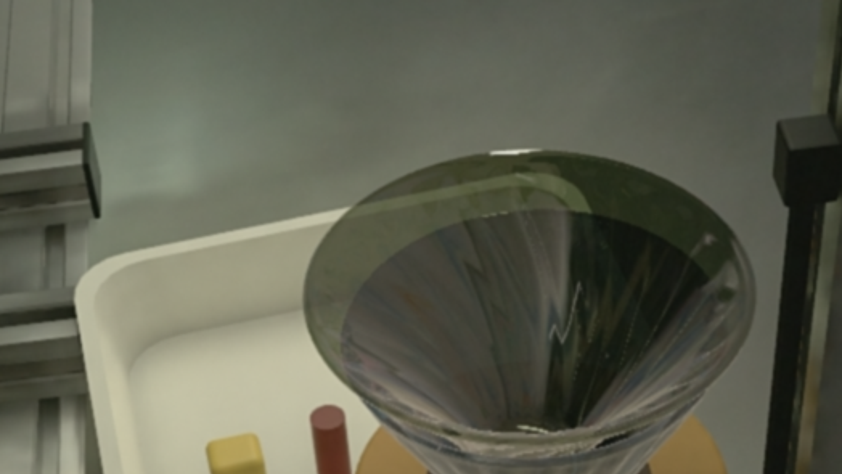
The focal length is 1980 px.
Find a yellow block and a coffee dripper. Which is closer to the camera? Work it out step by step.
Yellow block: at (240, 471), depth ≈ 64.8 cm
Coffee dripper: at (551, 290), depth ≈ 52.5 cm
Depths: 52.5 < 64.8
Closer to the camera: coffee dripper
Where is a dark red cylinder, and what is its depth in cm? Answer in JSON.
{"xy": [335, 426], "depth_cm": 65.7}
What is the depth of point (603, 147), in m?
0.817
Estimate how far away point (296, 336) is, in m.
0.756
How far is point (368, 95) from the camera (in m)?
0.864
